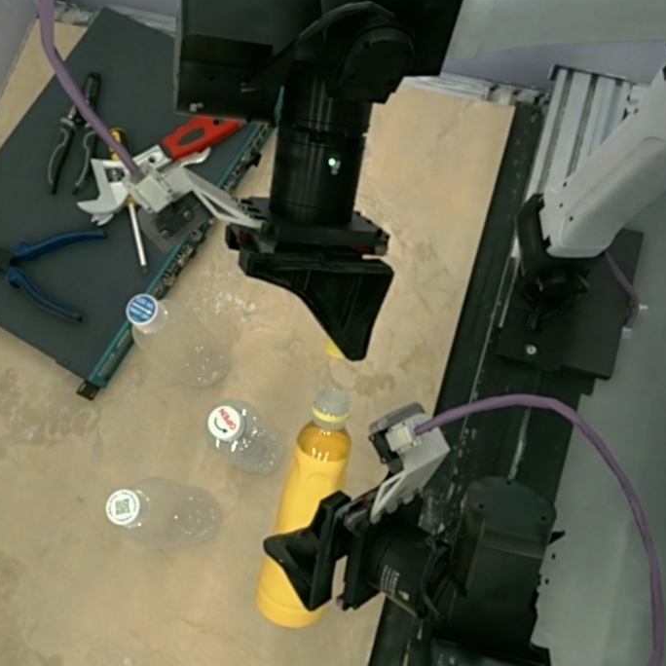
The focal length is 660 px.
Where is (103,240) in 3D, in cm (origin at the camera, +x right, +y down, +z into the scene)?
(-28.1, -11.3, 81.0)

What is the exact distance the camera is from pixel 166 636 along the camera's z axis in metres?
0.71

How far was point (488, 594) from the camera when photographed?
0.40 m

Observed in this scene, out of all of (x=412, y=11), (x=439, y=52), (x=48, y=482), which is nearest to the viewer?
(x=412, y=11)

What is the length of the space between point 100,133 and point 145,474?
48.2cm

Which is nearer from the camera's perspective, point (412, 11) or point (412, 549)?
point (412, 11)

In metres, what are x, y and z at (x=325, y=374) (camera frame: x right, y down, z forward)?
(-0.009, 0.050, 0.785)

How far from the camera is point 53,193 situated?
827 millimetres

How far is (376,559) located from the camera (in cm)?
47.8

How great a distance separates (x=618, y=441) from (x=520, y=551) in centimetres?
40.7

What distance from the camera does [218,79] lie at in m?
0.38

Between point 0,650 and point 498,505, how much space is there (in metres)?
0.61

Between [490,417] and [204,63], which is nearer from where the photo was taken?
[204,63]

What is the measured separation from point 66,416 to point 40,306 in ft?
0.45

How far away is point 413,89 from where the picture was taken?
0.89 meters

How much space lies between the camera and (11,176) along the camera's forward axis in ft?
2.78

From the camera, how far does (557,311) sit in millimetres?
732

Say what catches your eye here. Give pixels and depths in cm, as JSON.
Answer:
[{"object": "yellow bottle", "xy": [322, 462], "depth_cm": 51.0}, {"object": "black wire stripper pliers", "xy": [65, 132], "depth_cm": 84.4}, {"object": "small clear bottle", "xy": [264, 459], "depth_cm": 68.0}, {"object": "blue cutting pliers", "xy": [60, 239], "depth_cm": 79.6}]
